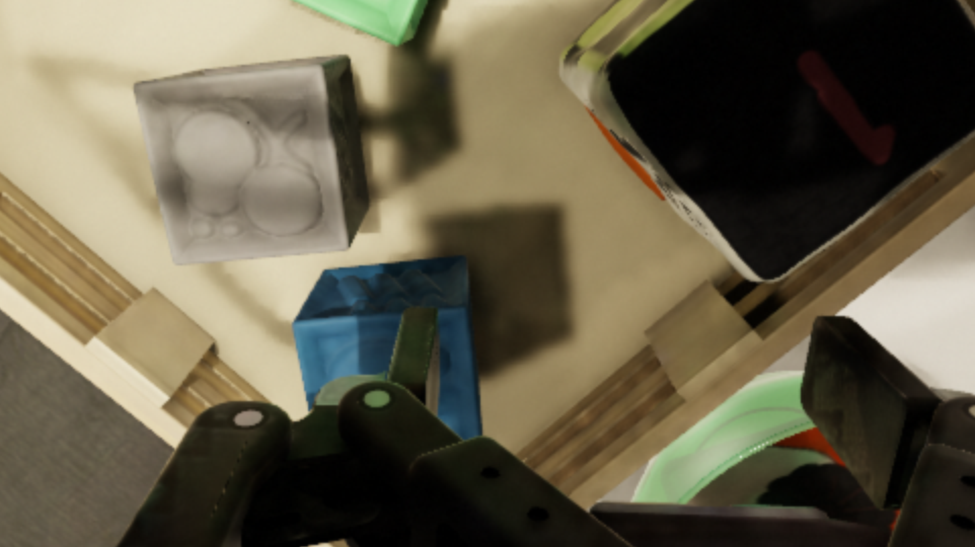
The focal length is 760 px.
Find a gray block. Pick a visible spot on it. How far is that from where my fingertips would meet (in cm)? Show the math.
Where the fingertips would meet: at (613, 332), depth ~ 17.1 cm
Gray block: at (280, 136), depth ~ 21.8 cm
Forward = object depth - fingertip depth = 21.8 - 17.1 = 4.7 cm
Right of the fingertips ~ -8.5 cm
Down from the fingertips ~ -5.3 cm
Total distance = sqrt(forward**2 + right**2 + down**2) = sqrt(4.7**2 + (-8.5)**2 + (-5.3)**2) = 11.1 cm
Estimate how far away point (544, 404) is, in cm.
30.2
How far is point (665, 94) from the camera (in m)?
0.186
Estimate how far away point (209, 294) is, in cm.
28.9
